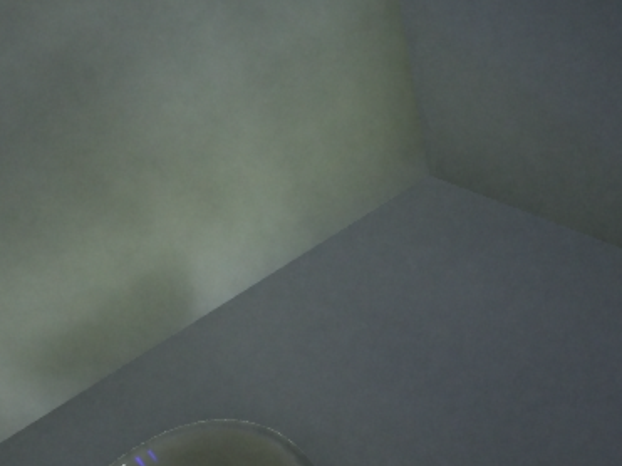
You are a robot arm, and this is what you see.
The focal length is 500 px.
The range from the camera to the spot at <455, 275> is 13.8 in.
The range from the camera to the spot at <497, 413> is 10.2 in.
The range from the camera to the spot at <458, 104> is 15.3 in.
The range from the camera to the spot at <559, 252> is 13.4 in.
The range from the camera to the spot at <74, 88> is 11.6 in.
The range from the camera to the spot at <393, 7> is 15.2 in.
